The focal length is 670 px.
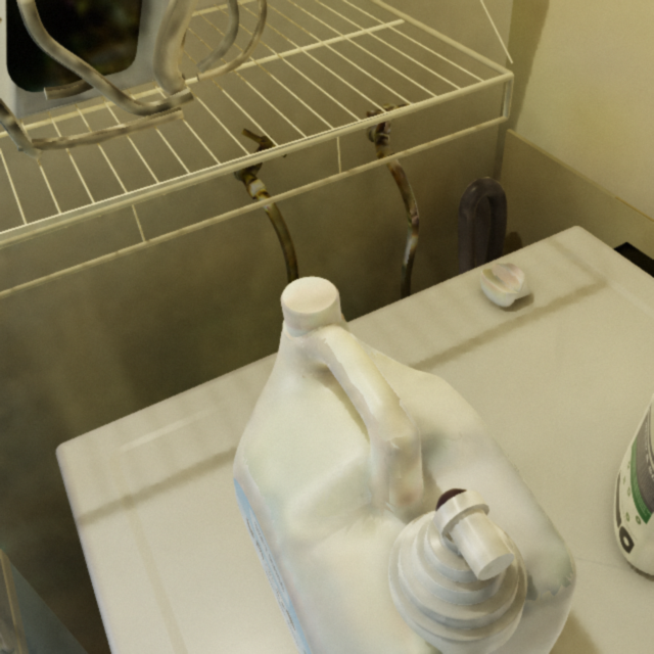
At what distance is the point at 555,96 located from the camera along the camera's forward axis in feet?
3.308

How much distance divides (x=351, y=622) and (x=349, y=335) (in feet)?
0.515

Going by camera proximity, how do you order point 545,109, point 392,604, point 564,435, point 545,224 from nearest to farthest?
point 392,604 < point 564,435 < point 545,109 < point 545,224

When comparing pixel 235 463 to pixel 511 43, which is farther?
pixel 511 43

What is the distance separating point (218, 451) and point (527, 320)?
0.373 m

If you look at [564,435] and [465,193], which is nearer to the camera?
[564,435]

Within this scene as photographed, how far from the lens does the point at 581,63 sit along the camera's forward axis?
0.936 metres

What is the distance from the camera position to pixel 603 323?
0.752 meters

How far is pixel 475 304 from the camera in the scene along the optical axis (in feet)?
2.590

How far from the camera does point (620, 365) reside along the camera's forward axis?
70.7 centimetres

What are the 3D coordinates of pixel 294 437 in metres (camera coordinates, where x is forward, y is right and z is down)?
(0.416, -0.020, 0.068)

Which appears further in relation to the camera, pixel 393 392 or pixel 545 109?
pixel 545 109

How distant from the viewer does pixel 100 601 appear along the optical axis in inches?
22.19

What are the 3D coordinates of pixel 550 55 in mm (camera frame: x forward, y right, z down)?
(988, 327, -398)

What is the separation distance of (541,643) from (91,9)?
578 millimetres

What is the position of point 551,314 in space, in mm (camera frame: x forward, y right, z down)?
(768, 256, -15)

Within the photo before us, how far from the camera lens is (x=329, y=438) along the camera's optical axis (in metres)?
0.405

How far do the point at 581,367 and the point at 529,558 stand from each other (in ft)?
1.243

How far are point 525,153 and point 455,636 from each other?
91.4 centimetres

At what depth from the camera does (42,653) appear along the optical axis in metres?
0.704

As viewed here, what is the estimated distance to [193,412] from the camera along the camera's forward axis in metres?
0.701

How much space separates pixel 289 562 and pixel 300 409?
0.307ft

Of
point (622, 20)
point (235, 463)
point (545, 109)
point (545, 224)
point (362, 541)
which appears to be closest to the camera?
point (362, 541)
